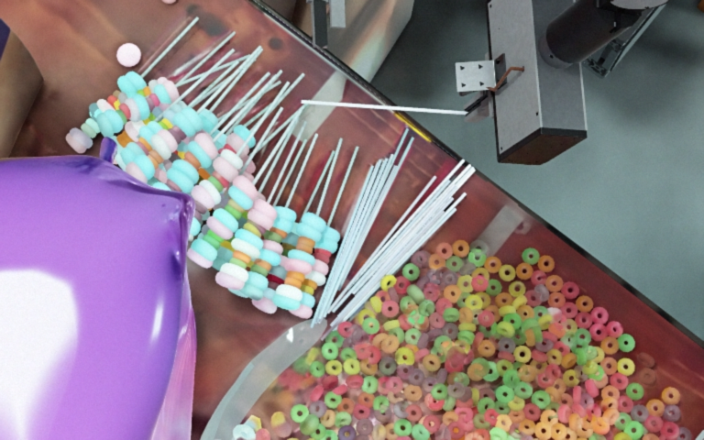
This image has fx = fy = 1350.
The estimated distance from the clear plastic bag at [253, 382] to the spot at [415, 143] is 1.0 ft.
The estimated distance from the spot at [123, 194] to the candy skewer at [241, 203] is 0.9 ft.
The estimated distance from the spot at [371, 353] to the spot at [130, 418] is 1.3 ft.
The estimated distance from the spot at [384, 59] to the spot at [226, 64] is 2.4 ft.
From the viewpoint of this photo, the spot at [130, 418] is 3.2 ft away.
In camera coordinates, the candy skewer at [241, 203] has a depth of 4.2 ft.
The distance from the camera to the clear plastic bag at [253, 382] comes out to 4.3 ft.
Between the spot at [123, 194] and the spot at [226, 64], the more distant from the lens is the spot at [226, 64].
